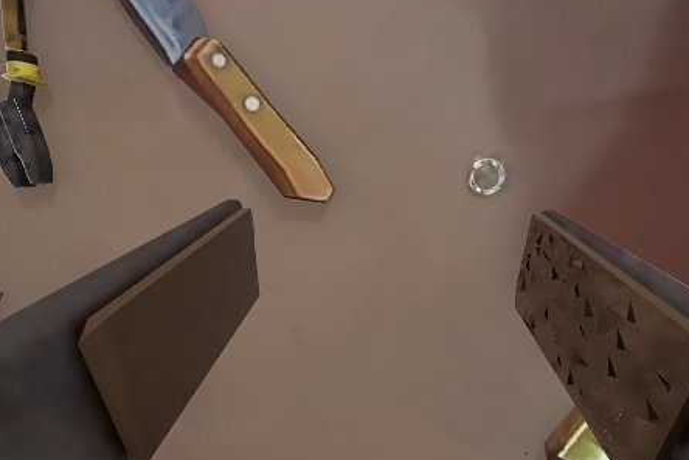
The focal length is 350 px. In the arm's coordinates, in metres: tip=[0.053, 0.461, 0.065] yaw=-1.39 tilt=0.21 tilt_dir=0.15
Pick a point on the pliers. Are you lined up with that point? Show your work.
Pliers: at (14, 142)
Spot straight below the gripper: (384, 211)
Error right in the image ~ -0.224 m
Error up in the image ~ 0.036 m
Image right, in the arm's axes = (cos(yaw), sin(yaw)) = (cos(-1.39), sin(-1.39)) = (0.180, -0.984)
Image up, in the arm's axes = (-sin(yaw), cos(yaw)) = (0.984, 0.180)
Move = error right * image right + error up * image up = -0.224 * (0.180, -0.984) + 0.036 * (0.984, 0.180) = (-0.005, 0.227) m
Target = tip + move = (0.053, 0.461) + (-0.005, 0.227) = (0.048, 0.688) m
Distance to move = sqrt((-0.005)**2 + 0.227**2) = 0.227 m
Lined up (within 0.02 m)? 0.227 >= 0.02, so no
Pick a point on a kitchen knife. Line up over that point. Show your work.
Kitchen knife: at (253, 118)
Spot straight below the gripper: (384, 211)
Error right in the image ~ -0.079 m
Error up in the image ~ 0.053 m
Image right, in the arm's axes = (cos(yaw), sin(yaw)) = (cos(-1.39), sin(-1.39)) = (0.180, -0.984)
Image up, in the arm's axes = (-sin(yaw), cos(yaw)) = (0.984, 0.180)
Move = error right * image right + error up * image up = -0.079 * (0.180, -0.984) + 0.053 * (0.984, 0.180) = (0.038, 0.087) m
Target = tip + move = (0.053, 0.461) + (0.038, 0.087) = (0.091, 0.548) m
Distance to move = sqrt(0.038**2 + 0.087**2) = 0.095 m
Already lined up (within 0.02 m)? 0.095 >= 0.02, so no
